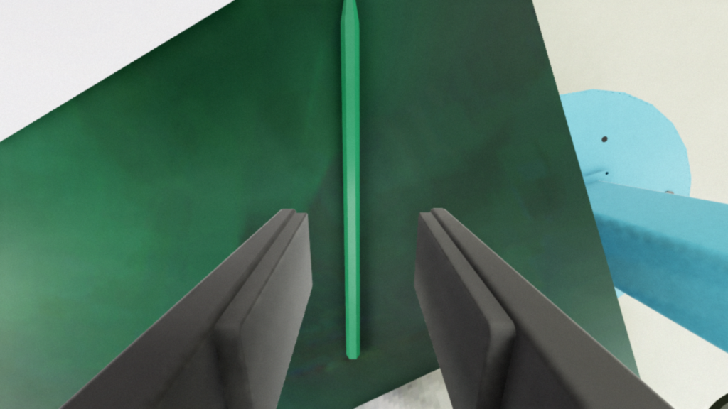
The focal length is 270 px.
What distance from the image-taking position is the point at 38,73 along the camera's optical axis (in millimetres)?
88

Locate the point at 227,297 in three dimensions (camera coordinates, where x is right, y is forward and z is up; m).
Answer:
(-0.018, 0.035, -0.012)

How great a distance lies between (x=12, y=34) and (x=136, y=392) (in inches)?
4.29

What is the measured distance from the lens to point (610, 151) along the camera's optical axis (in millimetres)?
596

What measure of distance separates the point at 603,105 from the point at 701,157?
68.5 cm

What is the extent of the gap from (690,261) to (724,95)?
3.171 ft

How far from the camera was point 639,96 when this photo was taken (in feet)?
2.73

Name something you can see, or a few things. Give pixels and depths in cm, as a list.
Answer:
- green pencil (352, 68): 10.3 cm

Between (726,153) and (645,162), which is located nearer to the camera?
(645,162)

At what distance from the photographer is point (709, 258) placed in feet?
1.05

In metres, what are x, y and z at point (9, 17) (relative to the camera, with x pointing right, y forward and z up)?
(-0.089, 0.067, 0.047)

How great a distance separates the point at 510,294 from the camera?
0.115ft

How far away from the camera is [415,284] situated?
0.07 m

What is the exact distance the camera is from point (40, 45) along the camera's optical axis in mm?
79

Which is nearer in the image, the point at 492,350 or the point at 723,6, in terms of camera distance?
the point at 492,350

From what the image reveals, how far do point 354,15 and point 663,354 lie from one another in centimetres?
170.4

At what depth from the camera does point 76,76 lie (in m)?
0.10

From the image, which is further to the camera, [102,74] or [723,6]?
[723,6]
